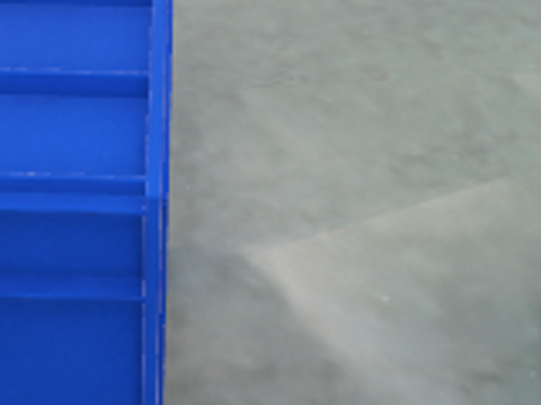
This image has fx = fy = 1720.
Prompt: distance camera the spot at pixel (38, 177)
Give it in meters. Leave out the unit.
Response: 0.95

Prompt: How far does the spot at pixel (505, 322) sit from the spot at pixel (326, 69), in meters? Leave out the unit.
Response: 0.34

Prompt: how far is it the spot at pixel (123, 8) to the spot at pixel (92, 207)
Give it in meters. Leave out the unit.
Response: 0.20

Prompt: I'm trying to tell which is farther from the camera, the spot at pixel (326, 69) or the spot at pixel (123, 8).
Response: spot at pixel (326, 69)

